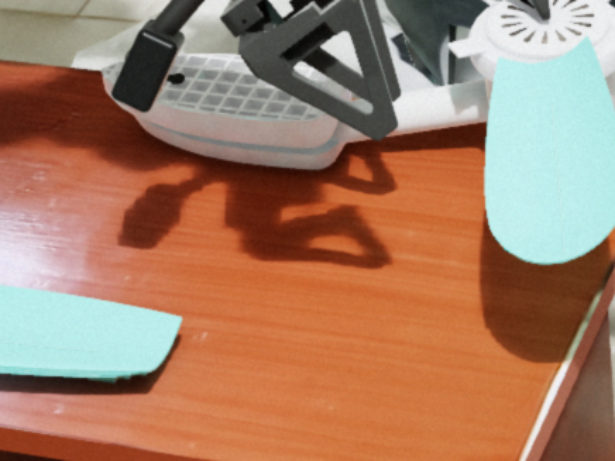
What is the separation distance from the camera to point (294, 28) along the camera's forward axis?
45.80 inches

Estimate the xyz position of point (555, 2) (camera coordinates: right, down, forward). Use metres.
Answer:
(0.144, -0.133, 1.330)

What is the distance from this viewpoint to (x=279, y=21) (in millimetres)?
1218

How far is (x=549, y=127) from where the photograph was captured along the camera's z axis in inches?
48.79

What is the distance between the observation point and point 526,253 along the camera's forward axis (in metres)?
1.157

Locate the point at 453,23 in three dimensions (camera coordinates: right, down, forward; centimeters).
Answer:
(12.3, -17.4, 192.0)

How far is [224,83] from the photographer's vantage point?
1.401m

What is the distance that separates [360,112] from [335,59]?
96 millimetres

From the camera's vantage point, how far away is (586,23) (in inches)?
51.53

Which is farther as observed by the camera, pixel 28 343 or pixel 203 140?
pixel 203 140

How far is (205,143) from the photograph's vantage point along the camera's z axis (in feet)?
4.593

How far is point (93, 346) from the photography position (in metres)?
1.268

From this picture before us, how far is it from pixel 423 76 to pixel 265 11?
2.517 feet

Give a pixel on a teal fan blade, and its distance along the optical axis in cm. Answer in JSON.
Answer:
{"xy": [93, 327], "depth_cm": 127.9}

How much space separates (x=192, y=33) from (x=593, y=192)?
2.924 ft

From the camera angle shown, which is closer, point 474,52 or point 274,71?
point 274,71

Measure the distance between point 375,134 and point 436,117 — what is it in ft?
0.567
